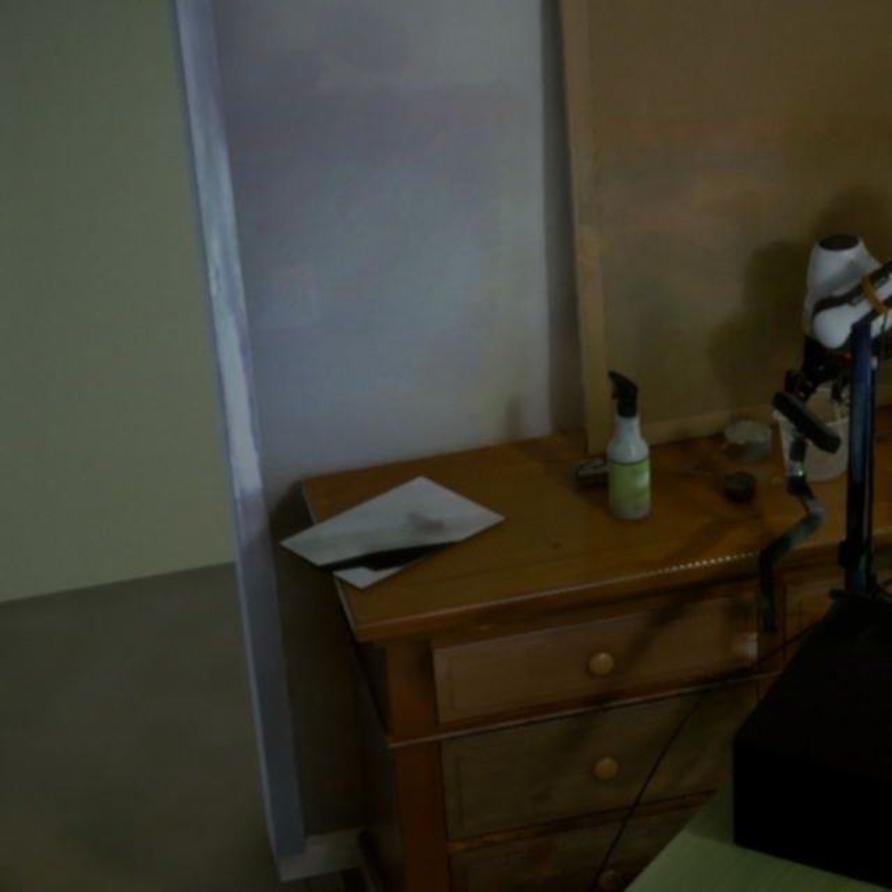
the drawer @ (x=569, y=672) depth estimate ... 444 centimeters
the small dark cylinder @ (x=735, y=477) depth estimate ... 454 centimeters
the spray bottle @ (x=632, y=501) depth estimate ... 445 centimeters
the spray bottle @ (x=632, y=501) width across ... 7 centimeters
